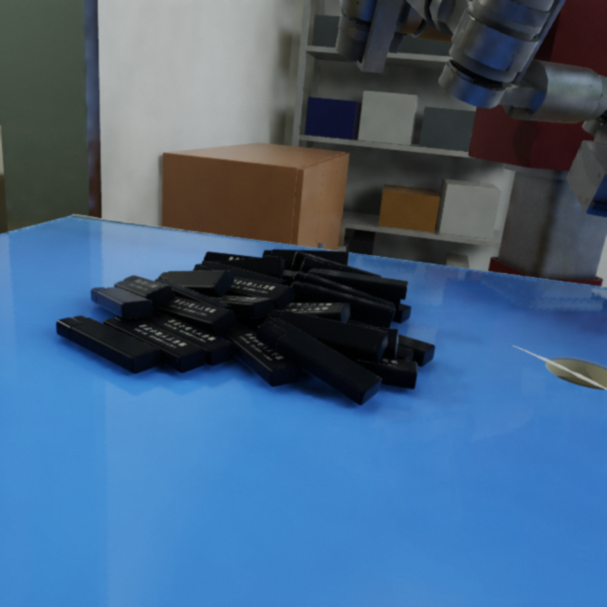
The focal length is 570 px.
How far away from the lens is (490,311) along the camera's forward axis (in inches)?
20.01

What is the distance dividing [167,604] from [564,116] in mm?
619

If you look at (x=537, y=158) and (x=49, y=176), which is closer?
(x=537, y=158)

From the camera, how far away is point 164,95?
1.77 meters

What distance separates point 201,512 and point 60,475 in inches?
2.49

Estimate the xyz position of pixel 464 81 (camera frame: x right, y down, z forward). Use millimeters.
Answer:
(150, -208, 536)

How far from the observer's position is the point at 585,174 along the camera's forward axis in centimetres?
56.6

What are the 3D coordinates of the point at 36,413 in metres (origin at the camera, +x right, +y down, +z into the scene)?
(-0.131, 0.054, 0.281)

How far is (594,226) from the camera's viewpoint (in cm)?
89.6

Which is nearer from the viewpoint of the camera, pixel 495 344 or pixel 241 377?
pixel 241 377

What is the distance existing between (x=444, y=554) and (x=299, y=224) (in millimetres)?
1587

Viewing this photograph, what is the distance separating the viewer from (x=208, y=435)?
10.85 inches

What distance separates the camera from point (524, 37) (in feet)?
1.66

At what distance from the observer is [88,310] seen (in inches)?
16.51

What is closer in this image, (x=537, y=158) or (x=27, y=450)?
(x=27, y=450)

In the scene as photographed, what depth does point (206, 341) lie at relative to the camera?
351 millimetres

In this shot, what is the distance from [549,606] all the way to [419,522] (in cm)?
5.3
